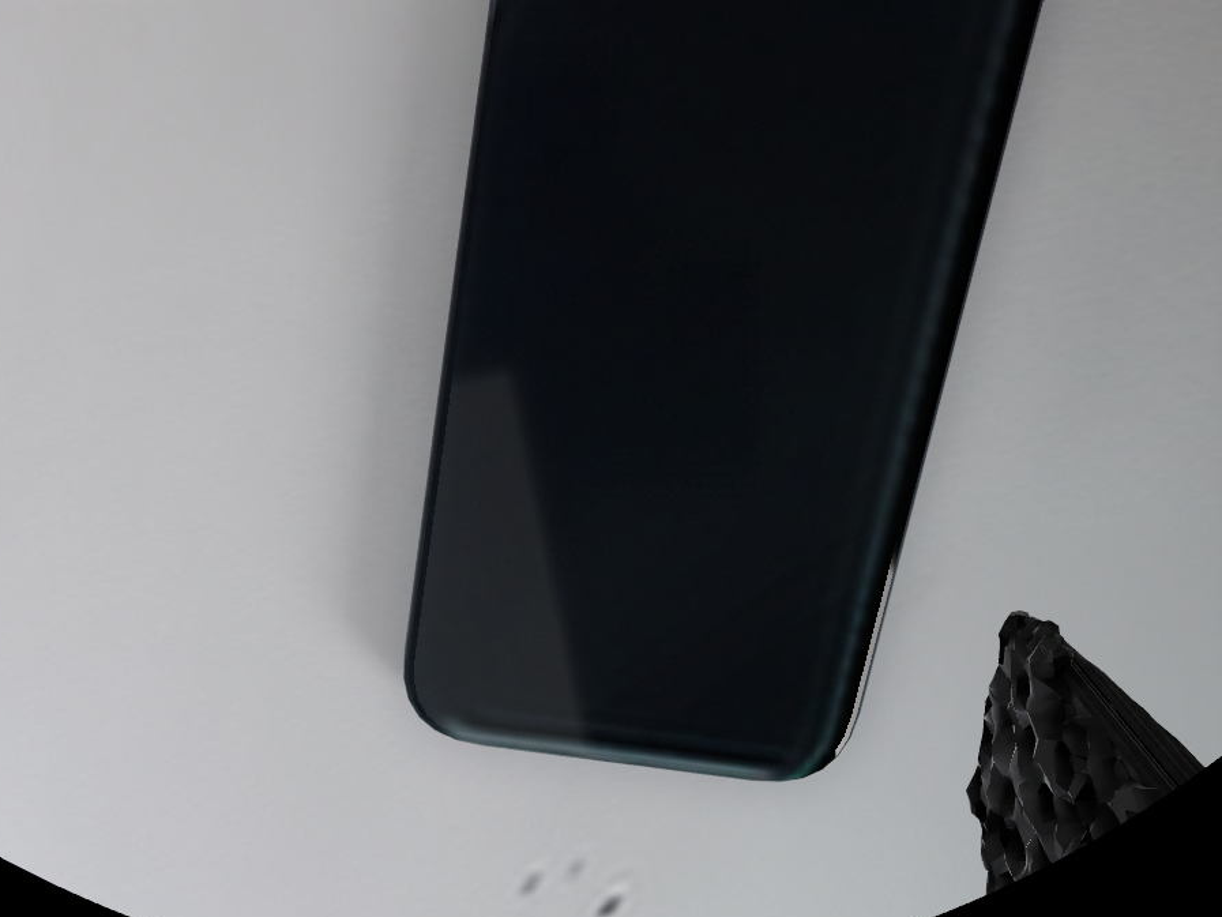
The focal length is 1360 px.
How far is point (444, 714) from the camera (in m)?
0.235
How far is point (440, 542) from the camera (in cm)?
22.5
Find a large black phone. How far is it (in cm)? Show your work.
Pixel: (696, 526)
Edges: (446, 331), (942, 396)
Span in the image = √((942 - 446)² + (396 - 331)²) = 500 px
Actual span ≈ 8.0 cm
Depth = focal length · actual span / span in the image = 1360 · 8.0 / 500 = 21.8 cm
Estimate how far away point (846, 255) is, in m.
0.210
